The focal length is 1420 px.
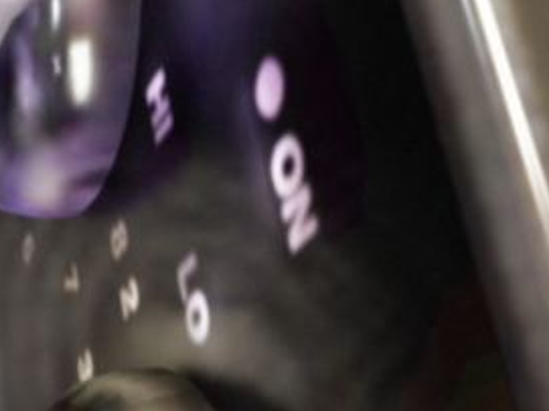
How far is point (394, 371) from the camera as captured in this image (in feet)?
0.356

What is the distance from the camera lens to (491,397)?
0.098m

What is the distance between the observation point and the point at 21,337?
0.633 ft

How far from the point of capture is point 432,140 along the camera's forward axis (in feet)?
0.341

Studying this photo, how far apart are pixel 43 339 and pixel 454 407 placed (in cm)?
9.3

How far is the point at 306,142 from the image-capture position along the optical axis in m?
0.120

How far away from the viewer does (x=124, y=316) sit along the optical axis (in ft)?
0.518

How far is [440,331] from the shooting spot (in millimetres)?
103

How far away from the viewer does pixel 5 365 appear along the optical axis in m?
0.200

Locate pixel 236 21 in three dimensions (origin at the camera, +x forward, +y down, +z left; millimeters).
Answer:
(132, -17, 4)

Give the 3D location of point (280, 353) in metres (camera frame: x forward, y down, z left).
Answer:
(0.125, 0.013, -0.001)

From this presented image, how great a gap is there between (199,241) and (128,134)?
0.022 meters

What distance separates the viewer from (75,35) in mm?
150

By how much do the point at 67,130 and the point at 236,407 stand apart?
4.0 centimetres

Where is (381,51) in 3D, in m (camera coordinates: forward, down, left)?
(0.110, -0.012, -0.008)
